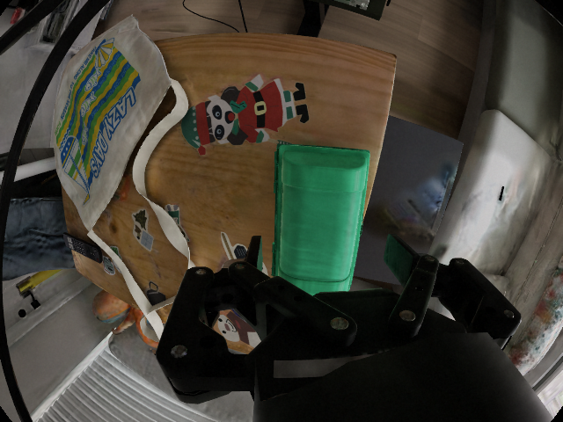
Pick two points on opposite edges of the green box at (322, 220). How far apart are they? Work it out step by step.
Actual span ≈ 7.9 cm
Edge pixels: (274, 217), (363, 224)
Span in pixels = √((363 − 274)² + (224 − 217)²) = 89 px
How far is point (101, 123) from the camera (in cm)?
27.2
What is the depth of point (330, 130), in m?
0.24
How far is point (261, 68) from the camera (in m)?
0.24
